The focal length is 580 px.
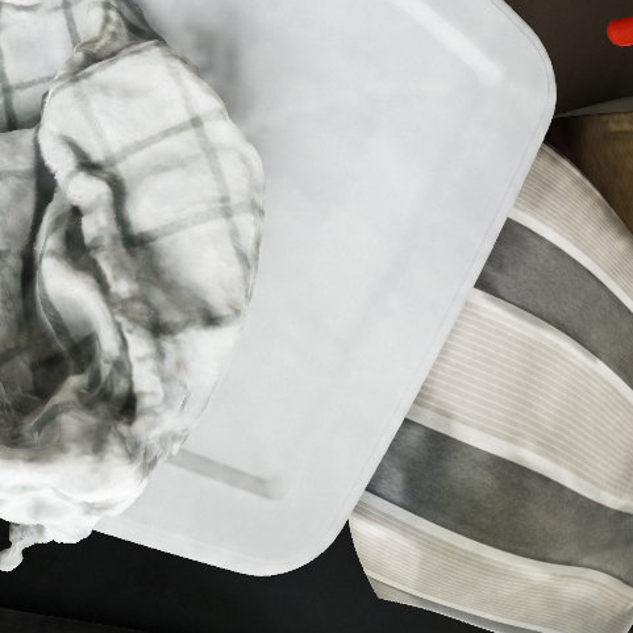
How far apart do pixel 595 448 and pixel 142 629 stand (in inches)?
16.21

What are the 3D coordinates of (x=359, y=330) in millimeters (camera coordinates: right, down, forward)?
(25, 8, 334)

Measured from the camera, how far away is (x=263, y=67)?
296 mm

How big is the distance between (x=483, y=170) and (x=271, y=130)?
0.433 feet

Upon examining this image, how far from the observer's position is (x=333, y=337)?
332mm

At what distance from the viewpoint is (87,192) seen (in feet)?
0.661

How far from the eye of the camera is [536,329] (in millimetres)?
387

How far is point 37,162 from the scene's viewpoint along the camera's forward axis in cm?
20.8

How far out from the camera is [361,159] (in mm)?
326

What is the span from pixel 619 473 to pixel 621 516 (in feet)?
0.185

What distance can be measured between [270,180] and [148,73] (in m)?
0.113

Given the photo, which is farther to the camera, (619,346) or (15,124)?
(619,346)

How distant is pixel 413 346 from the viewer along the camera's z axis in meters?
0.345

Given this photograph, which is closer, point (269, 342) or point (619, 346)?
point (269, 342)

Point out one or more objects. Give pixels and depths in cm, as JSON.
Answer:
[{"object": "white checkered cloth", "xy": [42, 354], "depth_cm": 18.6}]

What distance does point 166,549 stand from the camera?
0.997ft

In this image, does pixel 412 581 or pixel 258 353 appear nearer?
pixel 258 353

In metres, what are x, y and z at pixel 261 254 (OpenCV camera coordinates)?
(-0.029, -0.034, 0.313)
